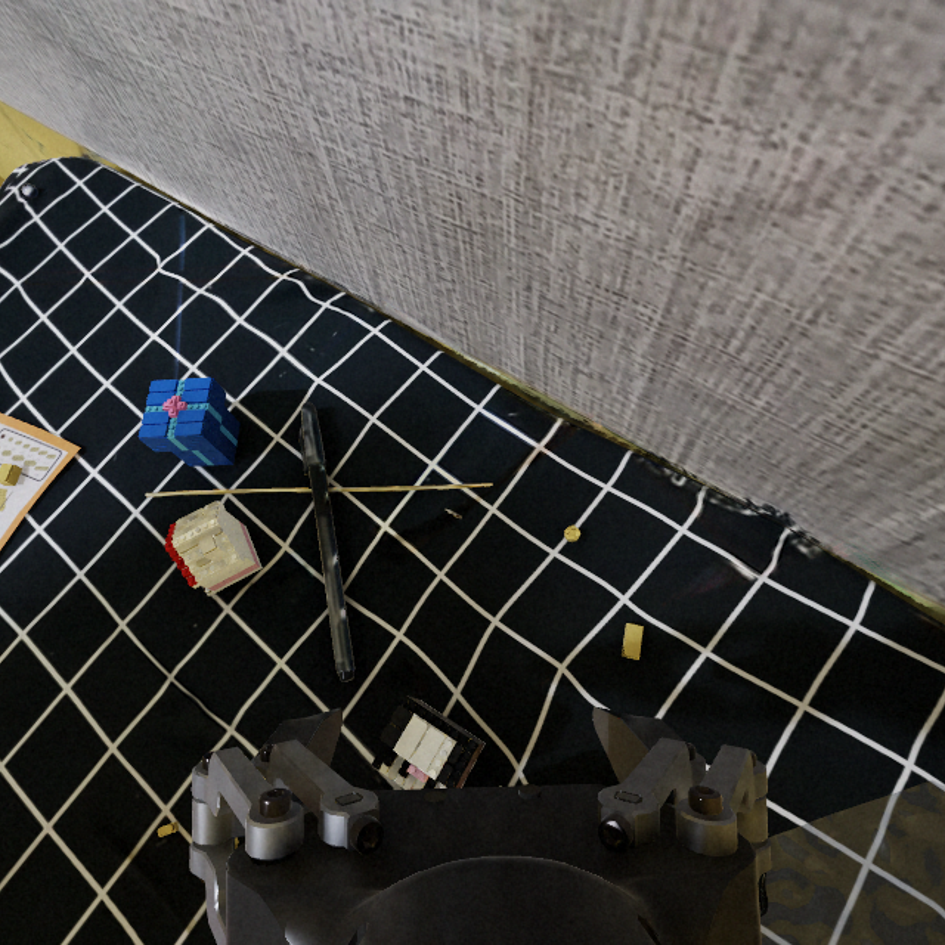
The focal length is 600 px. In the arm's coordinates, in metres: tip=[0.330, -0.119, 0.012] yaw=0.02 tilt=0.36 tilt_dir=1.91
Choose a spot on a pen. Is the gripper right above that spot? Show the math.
Pen: pixel (319, 476)
Where the gripper would land: (478, 715)
Error right in the image ~ -0.083 m
Error up in the image ~ 0.122 m
Image right, in the arm's axes = (cos(yaw), sin(yaw)) = (cos(0.02), sin(0.02)) = (1.000, 0.020)
Image up, in the arm's axes = (-sin(yaw), cos(yaw)) = (-0.020, 1.000)
Move = error right * image right + error up * image up = -0.083 * (1.000, 0.020) + 0.122 * (-0.020, 1.000) = (-0.085, 0.120) m
Goal = tip + move = (0.330, -0.119) + (-0.085, 0.120) = (0.245, 0.001) m
Distance to move = sqrt((-0.085)**2 + 0.120**2) = 0.147 m
Lined up (within 0.02 m)? 0.147 >= 0.02, so no
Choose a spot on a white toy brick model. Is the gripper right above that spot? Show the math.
White toy brick model: pixel (226, 547)
Where the gripper would land: (478, 715)
Error right in the image ~ -0.118 m
Error up in the image ~ 0.076 m
Image right, in the arm's axes = (cos(yaw), sin(yaw)) = (cos(0.02), sin(0.02)) = (1.000, 0.020)
Image up, in the arm's axes = (-sin(yaw), cos(yaw)) = (-0.020, 1.000)
Move = error right * image right + error up * image up = -0.118 * (1.000, 0.020) + 0.076 * (-0.020, 1.000) = (-0.120, 0.074) m
Goal = tip + move = (0.330, -0.119) + (-0.120, 0.074) = (0.210, -0.045) m
Distance to move = sqrt((-0.120)**2 + 0.074**2) = 0.141 m
Lined up (within 0.02 m)? 0.141 >= 0.02, so no
